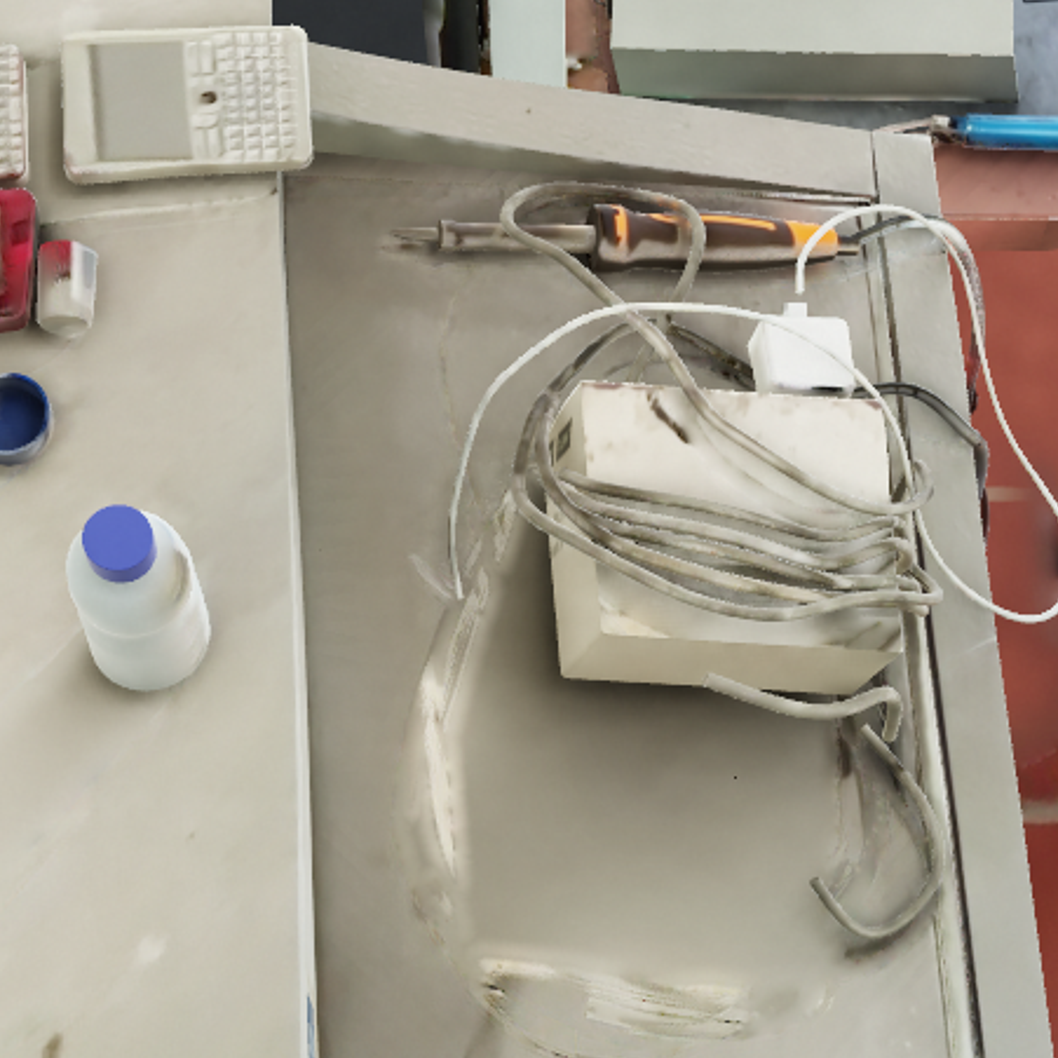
In reality, the keyboard phone at pixel [139, 76] is 0.07 metres wide.
The physical length of the keyboard phone at pixel [139, 76] comes to roughly 0.11 metres.
Along the camera's viewing axis, the blue cylinder at pixel [1019, 125] is 1.85 metres out.
